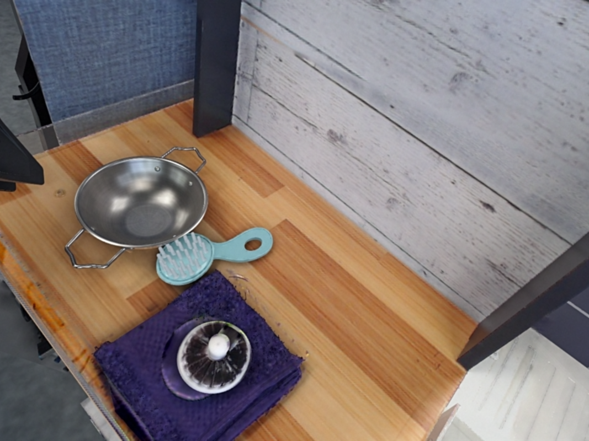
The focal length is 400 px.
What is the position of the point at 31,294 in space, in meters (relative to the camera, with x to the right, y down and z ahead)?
(-0.186, 0.053, 0.297)

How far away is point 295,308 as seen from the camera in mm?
325

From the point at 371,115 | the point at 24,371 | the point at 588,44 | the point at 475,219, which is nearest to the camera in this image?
the point at 588,44

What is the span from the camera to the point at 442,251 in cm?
33.6

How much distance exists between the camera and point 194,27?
1.378 ft

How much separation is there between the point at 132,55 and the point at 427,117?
0.928ft

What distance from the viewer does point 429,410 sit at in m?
0.291

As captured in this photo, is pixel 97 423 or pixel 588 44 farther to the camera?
pixel 97 423

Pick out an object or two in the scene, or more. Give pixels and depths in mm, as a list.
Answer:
- light blue hairbrush [176, 263]: 315 mm
- silver metal container [179, 203]: 364 mm
- round knobbed disc [211, 346]: 250 mm

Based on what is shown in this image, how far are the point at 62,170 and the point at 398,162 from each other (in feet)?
0.975

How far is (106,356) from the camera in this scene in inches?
10.58

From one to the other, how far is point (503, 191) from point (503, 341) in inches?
4.17

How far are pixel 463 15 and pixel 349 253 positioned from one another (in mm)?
211

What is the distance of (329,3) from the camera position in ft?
0.973

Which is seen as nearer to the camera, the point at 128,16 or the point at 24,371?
the point at 128,16

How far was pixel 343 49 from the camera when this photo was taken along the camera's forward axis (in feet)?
1.009

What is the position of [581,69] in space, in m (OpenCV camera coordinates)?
(0.155, -0.082, 0.209)

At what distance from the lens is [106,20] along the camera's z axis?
0.352m
